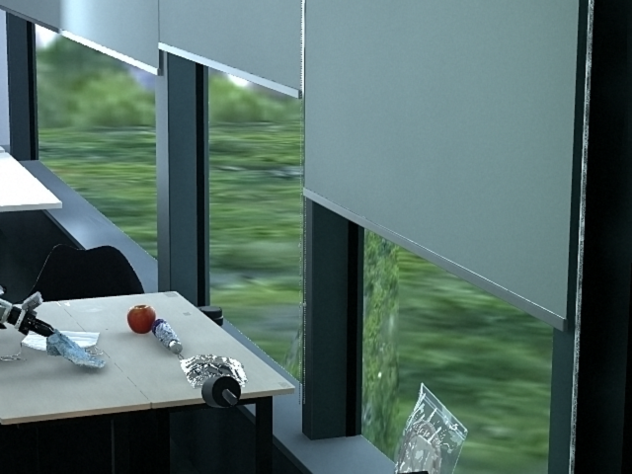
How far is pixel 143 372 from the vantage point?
14.785 ft

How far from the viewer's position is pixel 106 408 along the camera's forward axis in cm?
419.5

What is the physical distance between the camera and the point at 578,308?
328.3 centimetres

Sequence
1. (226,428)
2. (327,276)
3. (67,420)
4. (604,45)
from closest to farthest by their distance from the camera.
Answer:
(604,45) → (67,420) → (327,276) → (226,428)

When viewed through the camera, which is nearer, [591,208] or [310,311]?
[591,208]

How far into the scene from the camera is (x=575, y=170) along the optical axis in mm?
3273

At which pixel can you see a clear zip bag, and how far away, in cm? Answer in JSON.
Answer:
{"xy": [425, 434], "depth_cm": 426.0}

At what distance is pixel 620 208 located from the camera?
327.5 cm

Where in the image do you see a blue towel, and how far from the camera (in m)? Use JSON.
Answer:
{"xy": [80, 356], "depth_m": 4.454}

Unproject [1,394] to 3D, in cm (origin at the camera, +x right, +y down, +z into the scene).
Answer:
(-83.7, 41.9, 430.1)

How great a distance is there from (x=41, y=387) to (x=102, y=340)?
49.0 centimetres

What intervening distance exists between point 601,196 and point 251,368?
5.148ft

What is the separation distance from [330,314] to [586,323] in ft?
5.494

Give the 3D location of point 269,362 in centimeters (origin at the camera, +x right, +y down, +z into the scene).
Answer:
(-16.8, 45.0, 578.1)

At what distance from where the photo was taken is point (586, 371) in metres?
3.324

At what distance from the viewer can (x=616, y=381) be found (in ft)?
11.003

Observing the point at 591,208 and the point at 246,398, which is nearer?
the point at 591,208

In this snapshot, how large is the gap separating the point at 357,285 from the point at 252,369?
0.527 m

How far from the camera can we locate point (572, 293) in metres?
3.318
